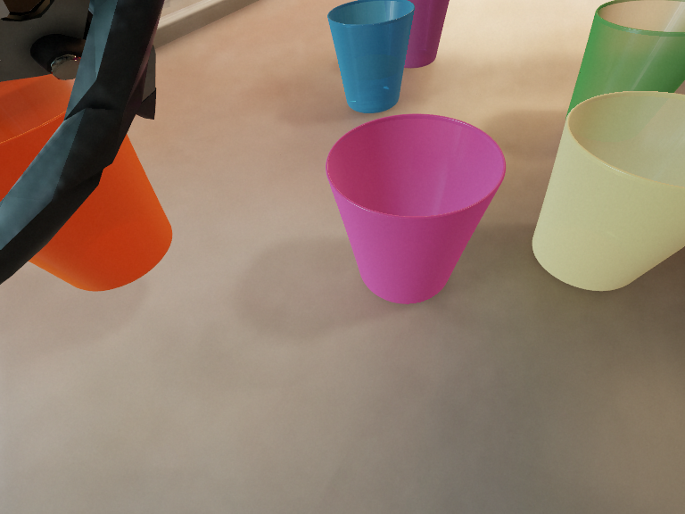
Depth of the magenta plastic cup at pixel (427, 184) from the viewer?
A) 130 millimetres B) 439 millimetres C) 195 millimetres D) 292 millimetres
C) 195 millimetres
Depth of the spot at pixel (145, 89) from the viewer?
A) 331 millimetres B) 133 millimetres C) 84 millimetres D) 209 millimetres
B) 133 millimetres
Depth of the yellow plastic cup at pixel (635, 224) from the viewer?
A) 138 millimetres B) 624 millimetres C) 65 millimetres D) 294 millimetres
A) 138 millimetres
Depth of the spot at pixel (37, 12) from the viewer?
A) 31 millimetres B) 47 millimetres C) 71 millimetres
C) 71 millimetres
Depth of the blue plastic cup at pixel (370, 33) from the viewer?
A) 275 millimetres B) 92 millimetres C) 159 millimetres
A) 275 millimetres
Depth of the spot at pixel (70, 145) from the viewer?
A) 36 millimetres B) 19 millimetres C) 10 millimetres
A) 36 millimetres
